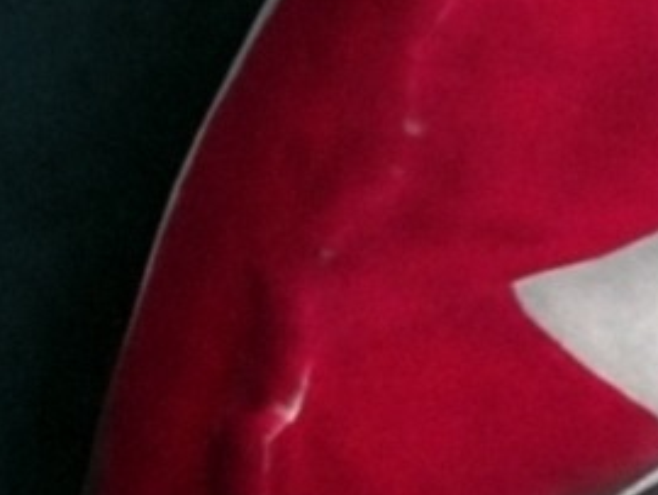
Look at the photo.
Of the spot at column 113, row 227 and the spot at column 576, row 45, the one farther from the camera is the spot at column 113, row 227.
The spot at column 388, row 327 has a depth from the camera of 7 inches.
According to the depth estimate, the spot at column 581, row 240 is 7 inches from the camera.
